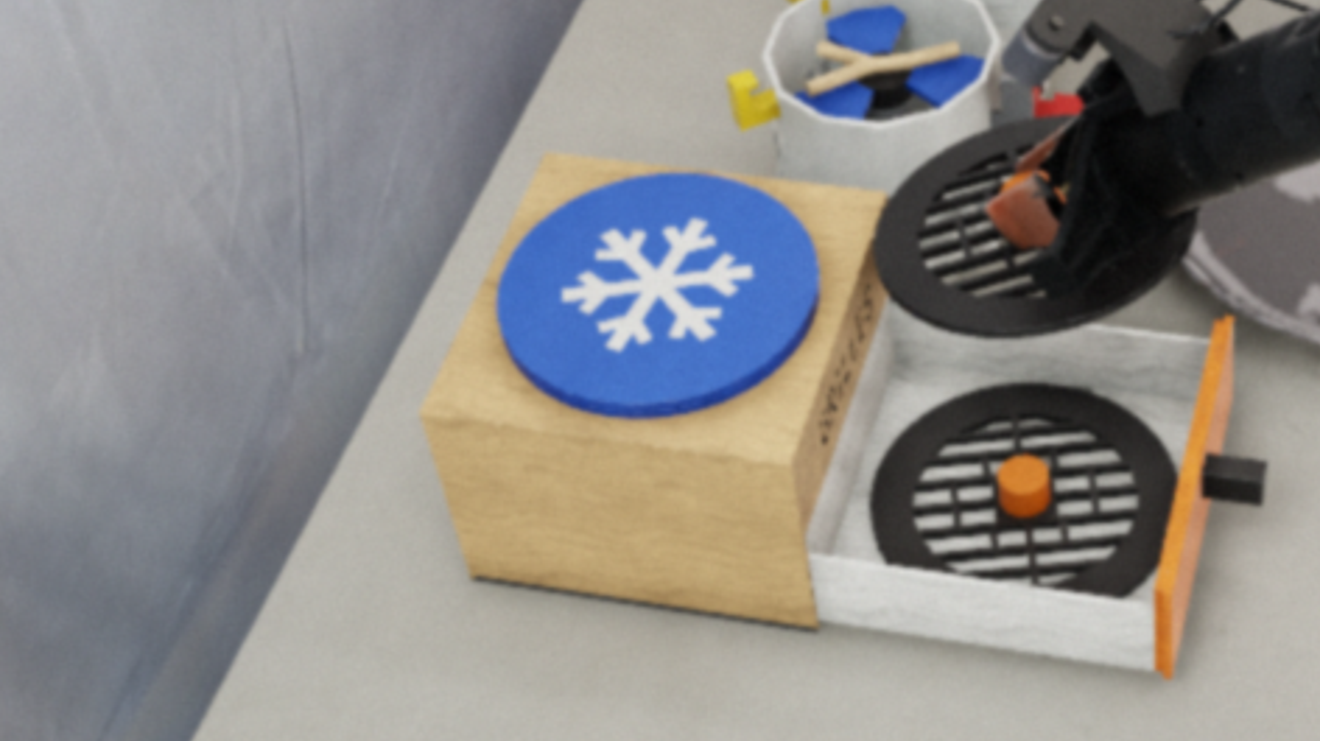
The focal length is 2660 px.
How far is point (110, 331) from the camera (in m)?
1.25
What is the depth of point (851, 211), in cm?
126.5
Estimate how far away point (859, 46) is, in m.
1.40
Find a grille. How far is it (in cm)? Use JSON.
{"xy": [1120, 429], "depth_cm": 130.2}
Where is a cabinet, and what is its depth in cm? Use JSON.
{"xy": [795, 543], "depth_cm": 120.0}
